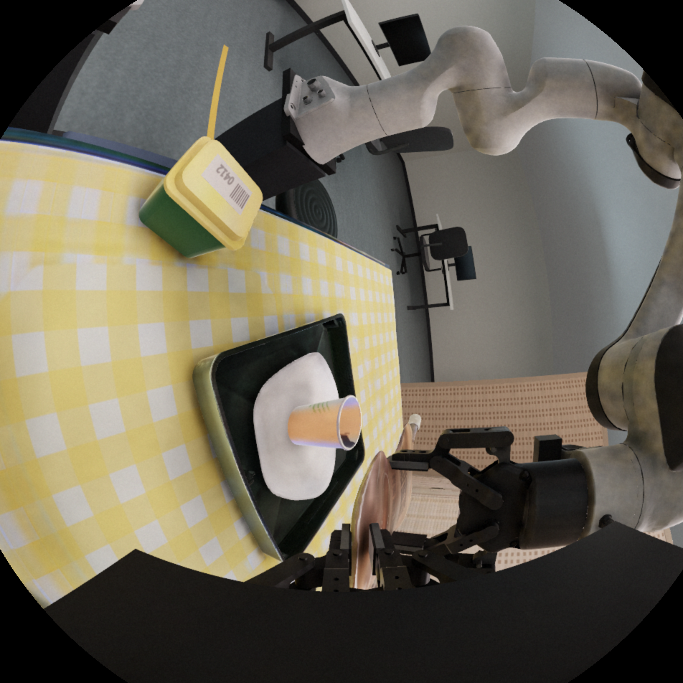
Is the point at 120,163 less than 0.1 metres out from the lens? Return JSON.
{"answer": false}
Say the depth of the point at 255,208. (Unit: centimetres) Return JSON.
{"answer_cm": 20.9}
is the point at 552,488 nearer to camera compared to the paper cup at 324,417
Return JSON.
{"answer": true}
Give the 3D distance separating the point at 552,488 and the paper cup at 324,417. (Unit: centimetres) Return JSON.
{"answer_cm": 25.2}
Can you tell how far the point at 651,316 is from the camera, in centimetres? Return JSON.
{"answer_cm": 17.0}
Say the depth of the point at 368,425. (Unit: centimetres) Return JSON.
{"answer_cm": 61.4}
